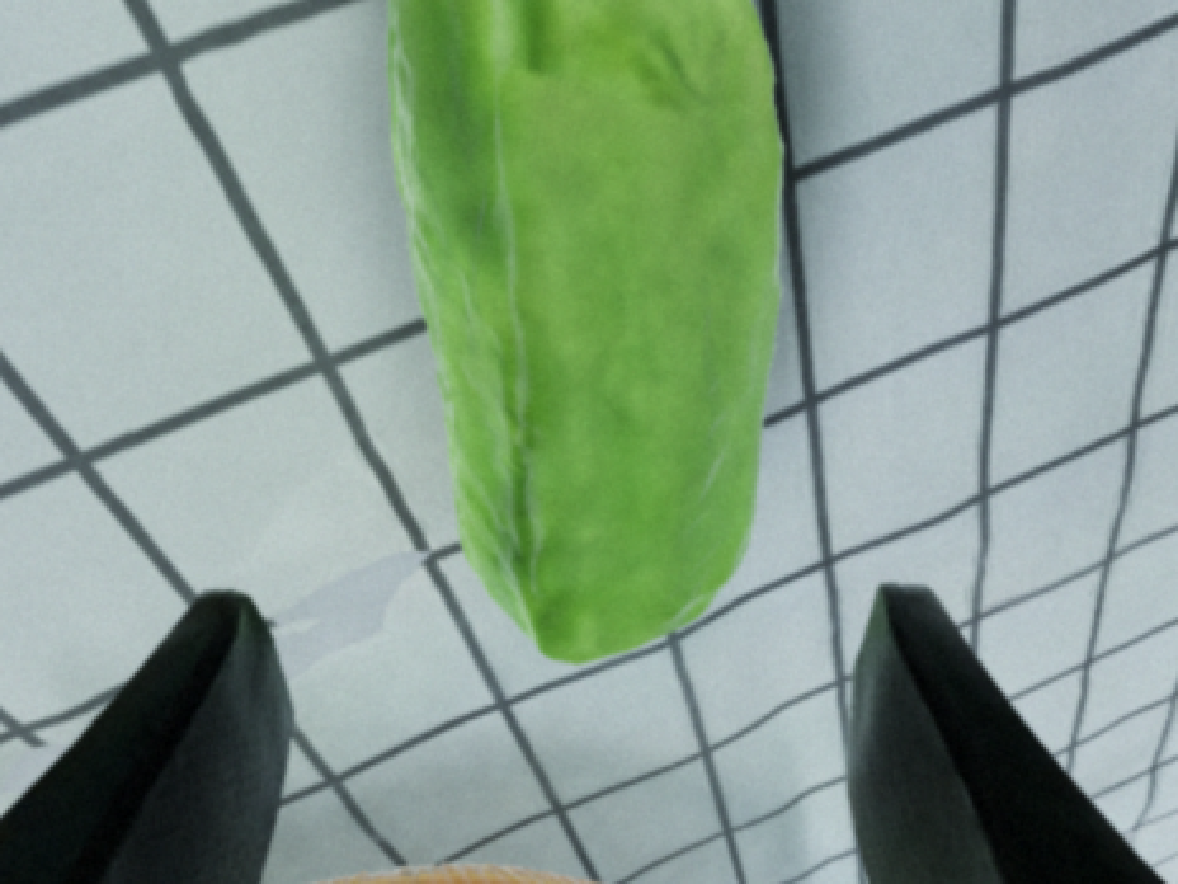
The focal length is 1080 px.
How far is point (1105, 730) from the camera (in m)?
0.358
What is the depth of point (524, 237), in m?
0.118
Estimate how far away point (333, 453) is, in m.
0.178
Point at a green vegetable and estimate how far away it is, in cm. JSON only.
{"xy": [554, 199], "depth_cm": 11.7}
